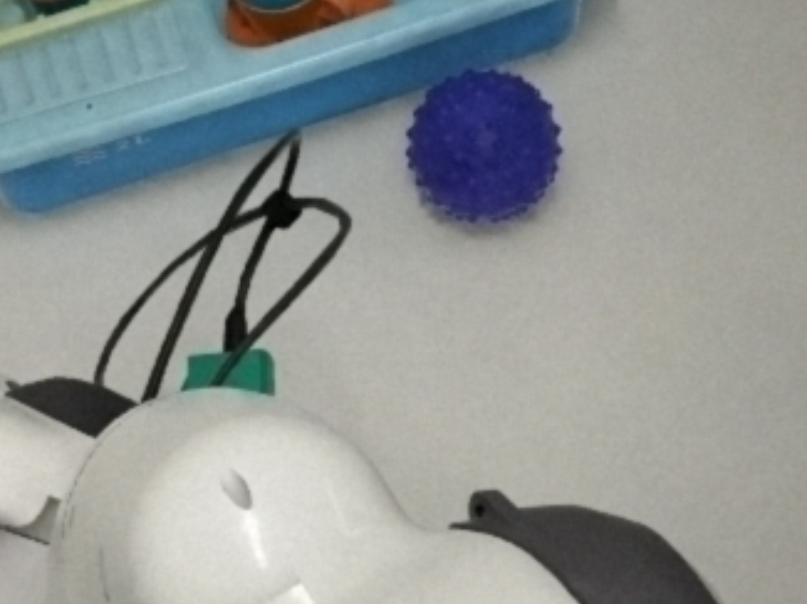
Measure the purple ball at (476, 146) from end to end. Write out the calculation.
Actual span ≈ 8.5 cm
Opposite edges: (409, 146), (561, 146)
Span in pixels = 561 - 409 = 152 px
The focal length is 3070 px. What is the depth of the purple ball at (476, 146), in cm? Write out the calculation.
Distance = focal length · actual span / span in pixels = 3070 · 8.5 / 152 = 171.7 cm
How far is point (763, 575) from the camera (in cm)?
160.3
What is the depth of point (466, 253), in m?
1.739
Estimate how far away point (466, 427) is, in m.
1.682
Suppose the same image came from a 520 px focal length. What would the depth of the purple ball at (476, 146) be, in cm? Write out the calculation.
Distance = focal length · actual span / span in pixels = 520 · 8.5 / 152 = 29.1 cm
